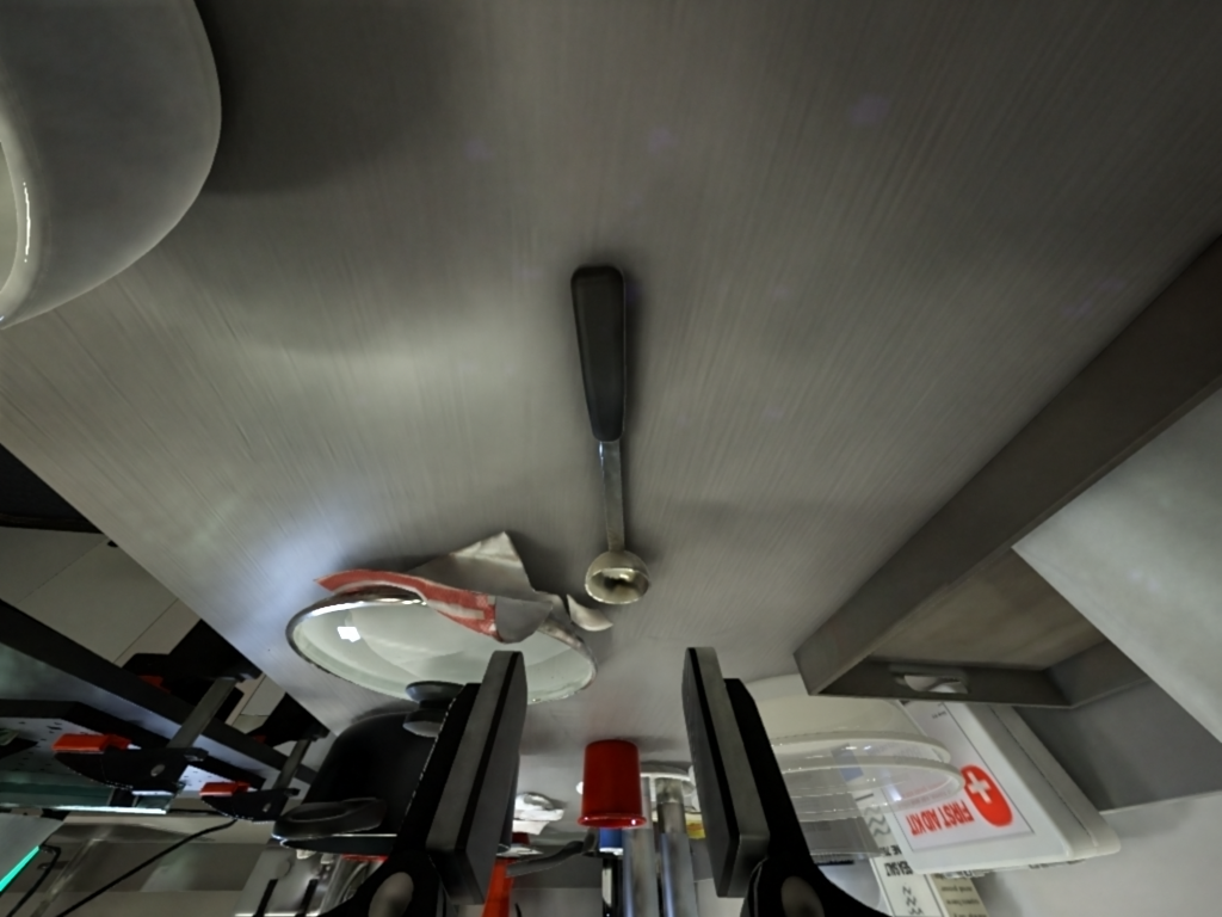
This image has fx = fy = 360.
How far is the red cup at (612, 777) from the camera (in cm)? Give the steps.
True size ≈ 11.7 cm
Edges: (612, 739), (612, 828)
Size in the image = 828 − 739 = 89 px
Distance from the camera = focal length × true size / size in the image = 360 × 11.7 / 89 = 47.3 cm
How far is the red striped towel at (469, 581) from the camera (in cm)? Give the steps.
True size ≈ 5.1 cm
Edges: (457, 623), (482, 539)
Size in the image = √((482 − 457)² + (623 − 539)²) = 88 px
Distance from the camera = focal length × true size / size in the image = 360 × 5.1 / 88 = 20.9 cm
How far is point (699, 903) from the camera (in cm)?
111.2
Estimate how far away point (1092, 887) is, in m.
0.33
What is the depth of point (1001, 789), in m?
0.32
